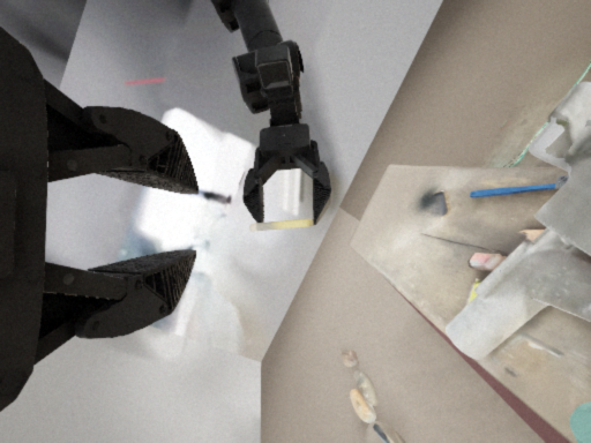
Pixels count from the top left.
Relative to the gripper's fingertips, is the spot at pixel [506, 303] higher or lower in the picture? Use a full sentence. The spot at pixel [506, 303] is lower in the picture.
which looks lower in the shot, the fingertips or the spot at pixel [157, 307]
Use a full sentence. The spot at pixel [157, 307] is lower in the shot.
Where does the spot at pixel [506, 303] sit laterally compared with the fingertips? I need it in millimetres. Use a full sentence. In the left-right direction, the spot at pixel [506, 303] is displaced from the claw by 288 mm to the right.
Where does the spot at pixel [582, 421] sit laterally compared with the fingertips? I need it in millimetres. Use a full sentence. In the left-right direction, the spot at pixel [582, 421] is displaced from the claw by 243 mm to the right.
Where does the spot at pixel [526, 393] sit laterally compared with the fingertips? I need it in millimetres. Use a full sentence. In the left-right direction, the spot at pixel [526, 393] is displaced from the claw by 303 mm to the right.
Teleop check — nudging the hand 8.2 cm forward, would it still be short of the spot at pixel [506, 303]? Yes.
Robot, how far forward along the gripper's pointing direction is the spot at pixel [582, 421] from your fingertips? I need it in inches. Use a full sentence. The spot at pixel [582, 421] lies ahead of the gripper tips, along the gripper axis, by 0.3 in.
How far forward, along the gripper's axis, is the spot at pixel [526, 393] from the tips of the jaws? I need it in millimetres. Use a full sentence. The remaining forward travel before the fingers are even with the spot at pixel [526, 393] is 154 mm.
